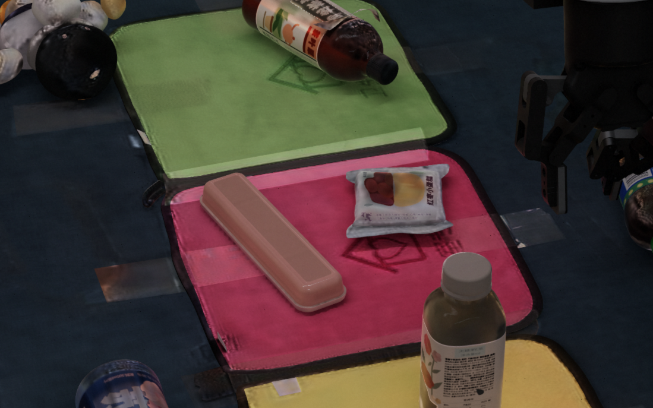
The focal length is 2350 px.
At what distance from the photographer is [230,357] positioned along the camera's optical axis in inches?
78.79

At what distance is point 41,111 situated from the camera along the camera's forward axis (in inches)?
91.02

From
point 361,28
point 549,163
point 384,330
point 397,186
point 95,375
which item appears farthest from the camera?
point 361,28

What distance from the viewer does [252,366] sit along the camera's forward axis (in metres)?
1.991

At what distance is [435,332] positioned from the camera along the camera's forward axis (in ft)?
5.960

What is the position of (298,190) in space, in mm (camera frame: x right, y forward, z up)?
(-26, 2201, 13)

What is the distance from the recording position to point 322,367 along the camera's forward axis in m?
1.991

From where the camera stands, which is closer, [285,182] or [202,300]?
[202,300]

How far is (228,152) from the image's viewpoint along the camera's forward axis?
225.1cm

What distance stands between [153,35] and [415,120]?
307mm

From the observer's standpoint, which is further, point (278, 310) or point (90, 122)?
point (90, 122)

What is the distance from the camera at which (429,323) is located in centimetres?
182.5

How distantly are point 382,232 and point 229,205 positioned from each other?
0.466 ft

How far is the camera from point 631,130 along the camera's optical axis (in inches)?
80.14

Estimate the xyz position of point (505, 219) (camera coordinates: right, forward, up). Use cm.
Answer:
(16.5, 217.1, -1.4)

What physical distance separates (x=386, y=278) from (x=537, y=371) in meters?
0.179

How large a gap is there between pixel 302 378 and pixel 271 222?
190 mm
